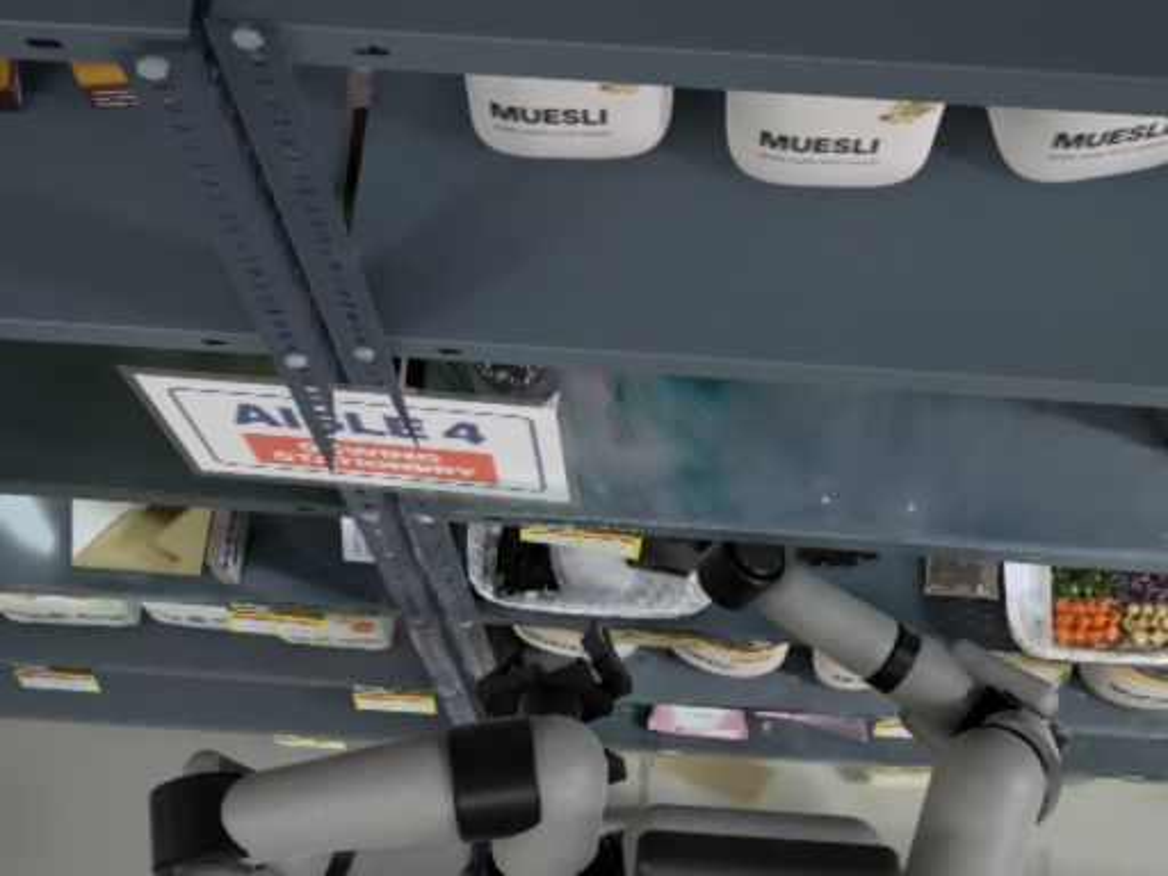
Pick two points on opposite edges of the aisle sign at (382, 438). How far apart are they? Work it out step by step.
Real span: about 31.5 cm
Edges: (155, 418), (574, 455)
Span in the image = sqrt((574 - 155)^2 + (455 - 418)^2) = 421 px
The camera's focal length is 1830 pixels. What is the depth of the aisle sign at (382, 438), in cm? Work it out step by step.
Distance = focal length * real span / span in the image = 1830 * 31.5 / 421 = 136.9 cm
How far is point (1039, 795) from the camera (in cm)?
135.0
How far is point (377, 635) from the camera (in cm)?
223.7
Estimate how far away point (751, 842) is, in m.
1.237
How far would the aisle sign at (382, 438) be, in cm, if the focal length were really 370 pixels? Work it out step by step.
Distance = focal length * real span / span in the image = 370 * 31.5 / 421 = 27.7 cm
